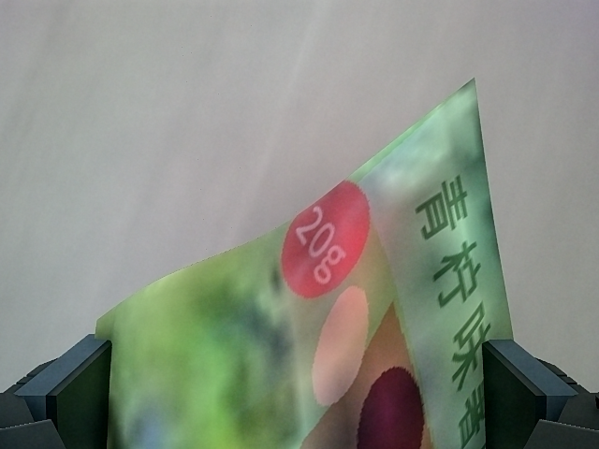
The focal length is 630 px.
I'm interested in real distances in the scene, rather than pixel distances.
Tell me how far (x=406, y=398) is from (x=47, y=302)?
16.6cm

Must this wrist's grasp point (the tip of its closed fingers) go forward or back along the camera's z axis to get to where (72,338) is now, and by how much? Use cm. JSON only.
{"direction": "forward", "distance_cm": 10.1}

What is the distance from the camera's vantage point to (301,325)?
0.352 ft

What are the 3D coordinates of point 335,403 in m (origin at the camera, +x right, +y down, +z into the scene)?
(0.006, 0.030, 0.107)

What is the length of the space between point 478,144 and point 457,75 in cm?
13.1

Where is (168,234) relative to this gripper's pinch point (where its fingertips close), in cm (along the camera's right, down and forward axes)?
(-4.9, -2.8, 10.6)

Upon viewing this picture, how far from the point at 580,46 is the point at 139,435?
0.22m

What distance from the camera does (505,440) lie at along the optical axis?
0.10 m

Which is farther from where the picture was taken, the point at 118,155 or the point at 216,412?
the point at 118,155

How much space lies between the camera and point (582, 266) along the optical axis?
233 mm

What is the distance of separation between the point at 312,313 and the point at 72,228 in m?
0.16

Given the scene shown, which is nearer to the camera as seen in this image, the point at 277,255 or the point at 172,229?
the point at 277,255

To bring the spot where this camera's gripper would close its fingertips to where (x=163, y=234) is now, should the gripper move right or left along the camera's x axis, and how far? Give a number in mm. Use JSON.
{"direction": "left", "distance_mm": 51}

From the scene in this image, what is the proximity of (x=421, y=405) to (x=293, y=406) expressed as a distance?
23 mm

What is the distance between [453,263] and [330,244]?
0.02 meters

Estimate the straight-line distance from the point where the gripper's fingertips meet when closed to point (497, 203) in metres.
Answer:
0.14

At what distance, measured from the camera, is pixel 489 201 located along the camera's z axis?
12.2 cm

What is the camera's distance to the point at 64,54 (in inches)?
9.68

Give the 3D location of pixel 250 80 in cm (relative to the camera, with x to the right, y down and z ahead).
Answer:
(-1.9, -5.6, 24.4)

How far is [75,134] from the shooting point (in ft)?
0.79

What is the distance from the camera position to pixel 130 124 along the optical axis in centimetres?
24.2

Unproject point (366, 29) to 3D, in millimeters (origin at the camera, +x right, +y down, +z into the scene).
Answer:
(26, -76, 246)

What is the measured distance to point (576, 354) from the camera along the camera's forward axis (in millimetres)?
229

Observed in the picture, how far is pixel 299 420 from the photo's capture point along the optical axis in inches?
4.15

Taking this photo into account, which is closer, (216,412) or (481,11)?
(216,412)
